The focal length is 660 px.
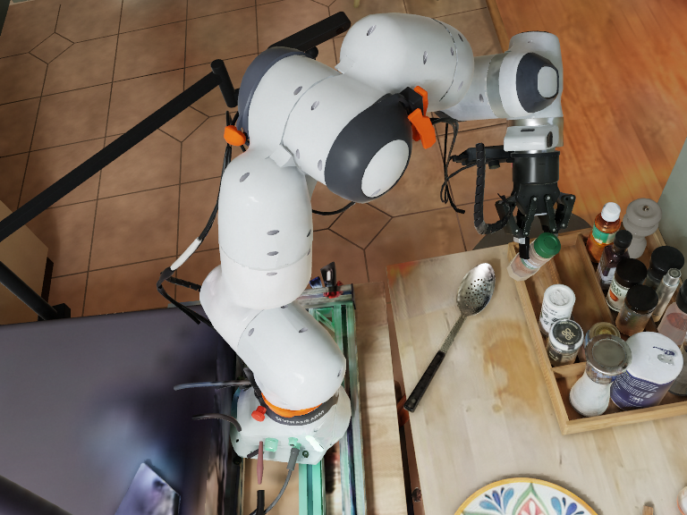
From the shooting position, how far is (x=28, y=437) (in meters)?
1.14

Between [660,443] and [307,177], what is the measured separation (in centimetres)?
75.8

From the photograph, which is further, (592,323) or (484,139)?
(484,139)

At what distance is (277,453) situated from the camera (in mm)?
1159

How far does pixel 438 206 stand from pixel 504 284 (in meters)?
1.28

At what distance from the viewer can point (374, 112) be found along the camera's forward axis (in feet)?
2.17

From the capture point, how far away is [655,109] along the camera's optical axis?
2.61 m

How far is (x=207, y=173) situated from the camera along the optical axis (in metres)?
2.80

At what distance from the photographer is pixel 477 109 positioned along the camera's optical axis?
0.99 meters

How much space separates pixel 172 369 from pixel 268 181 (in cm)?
60.3

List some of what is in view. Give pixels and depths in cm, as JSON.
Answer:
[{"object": "slotted spoon", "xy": [488, 272], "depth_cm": 125.0}, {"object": "container", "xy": [528, 267], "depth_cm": 111.6}]

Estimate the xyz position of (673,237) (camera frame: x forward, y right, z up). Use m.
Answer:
(1.229, 0.613, 0.037)

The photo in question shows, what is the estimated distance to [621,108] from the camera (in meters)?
2.64

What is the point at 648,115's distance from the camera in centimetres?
259.7

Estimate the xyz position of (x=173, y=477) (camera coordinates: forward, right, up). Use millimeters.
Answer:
(1065, -273, -355)

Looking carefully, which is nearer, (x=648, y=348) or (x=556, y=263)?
(x=648, y=348)

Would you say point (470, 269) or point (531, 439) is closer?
point (531, 439)

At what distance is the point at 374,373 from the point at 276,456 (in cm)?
25.1
